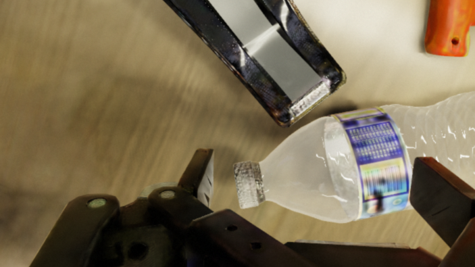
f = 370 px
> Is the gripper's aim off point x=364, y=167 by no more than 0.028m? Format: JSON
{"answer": false}
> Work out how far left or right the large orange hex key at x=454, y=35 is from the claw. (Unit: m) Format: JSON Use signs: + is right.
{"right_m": 0.103}
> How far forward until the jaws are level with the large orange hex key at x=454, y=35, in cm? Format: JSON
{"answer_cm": 8.0}
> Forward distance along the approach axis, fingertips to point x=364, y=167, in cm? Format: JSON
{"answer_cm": 2.9}
